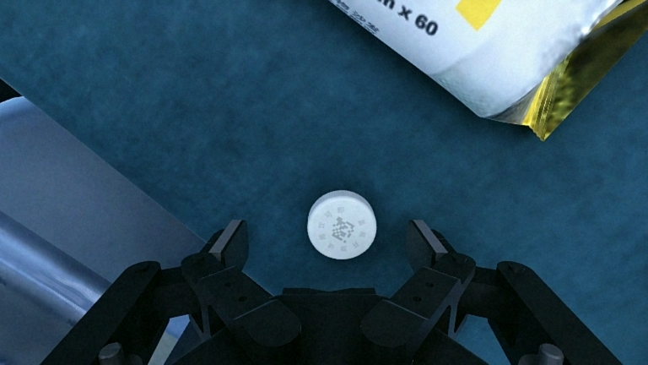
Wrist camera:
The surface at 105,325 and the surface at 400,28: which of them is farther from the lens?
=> The surface at 400,28
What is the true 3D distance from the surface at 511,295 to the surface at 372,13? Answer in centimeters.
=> 11.5 centimeters
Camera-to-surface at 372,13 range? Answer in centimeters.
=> 12.2 centimeters
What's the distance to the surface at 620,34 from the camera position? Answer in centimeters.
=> 13.8 centimeters
